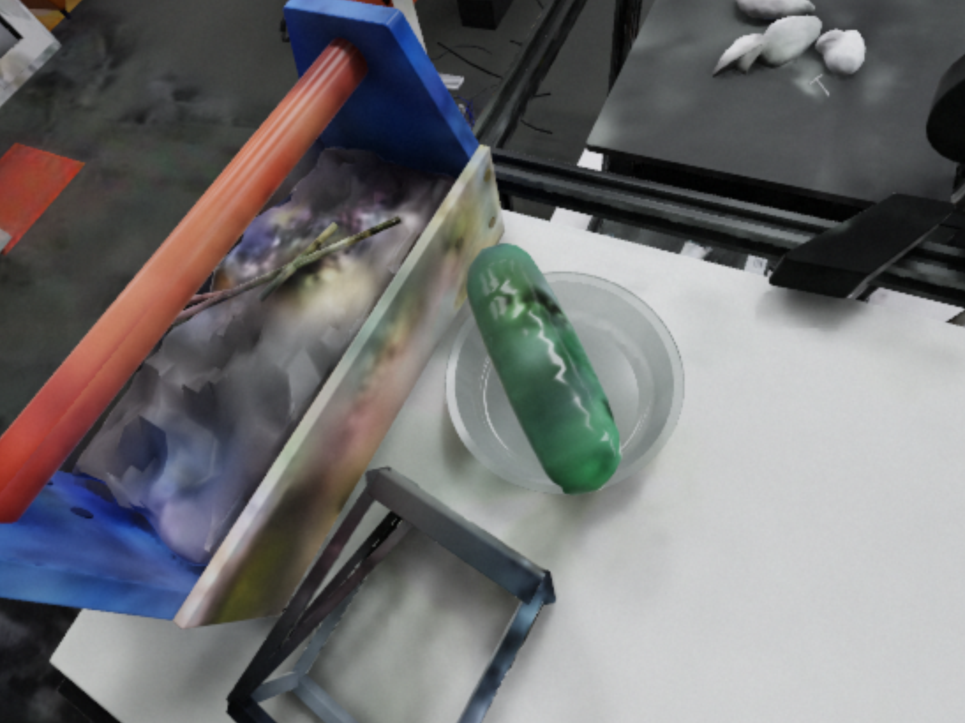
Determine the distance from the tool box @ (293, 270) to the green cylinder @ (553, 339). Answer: about 126 millimetres
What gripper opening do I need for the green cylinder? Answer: about 112 millimetres
